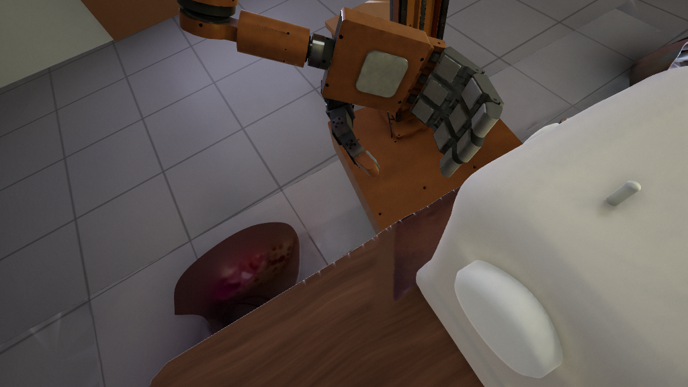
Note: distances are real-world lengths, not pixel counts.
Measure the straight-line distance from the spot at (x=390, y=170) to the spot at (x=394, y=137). 14.9 cm
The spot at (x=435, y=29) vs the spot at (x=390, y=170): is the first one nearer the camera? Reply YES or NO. YES
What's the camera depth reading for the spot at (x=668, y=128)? 17.2 cm
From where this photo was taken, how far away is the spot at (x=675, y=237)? 14.4 cm
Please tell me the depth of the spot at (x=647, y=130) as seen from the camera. 17.4 cm
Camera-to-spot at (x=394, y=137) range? 115.4 cm
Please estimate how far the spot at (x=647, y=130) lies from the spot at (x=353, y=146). 31.0 cm
